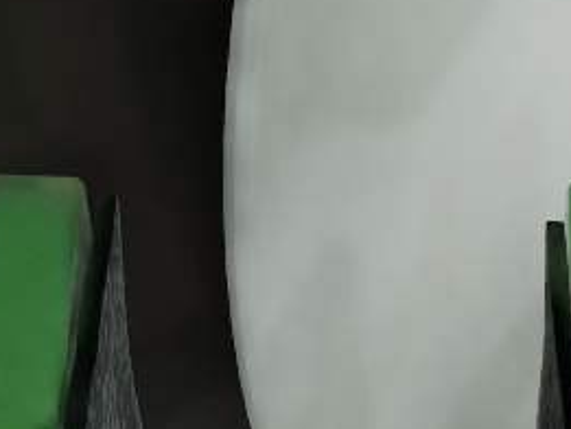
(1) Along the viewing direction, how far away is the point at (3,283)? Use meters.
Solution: 0.113m.
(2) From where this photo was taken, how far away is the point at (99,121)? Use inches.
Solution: 5.7in.
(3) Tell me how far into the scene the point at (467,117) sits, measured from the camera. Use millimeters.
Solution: 146mm.
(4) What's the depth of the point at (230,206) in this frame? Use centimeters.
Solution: 12.4cm.
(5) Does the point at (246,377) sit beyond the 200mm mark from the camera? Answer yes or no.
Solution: No.
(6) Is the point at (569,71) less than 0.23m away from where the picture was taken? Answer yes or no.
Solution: Yes.
